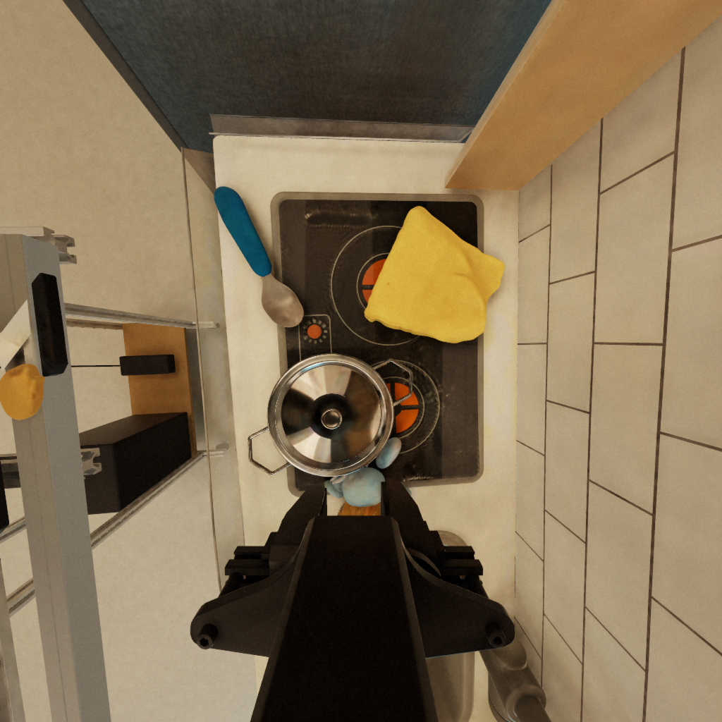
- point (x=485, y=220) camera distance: 229mm
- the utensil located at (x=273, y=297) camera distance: 211mm
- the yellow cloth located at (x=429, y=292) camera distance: 209mm
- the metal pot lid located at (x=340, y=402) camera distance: 195mm
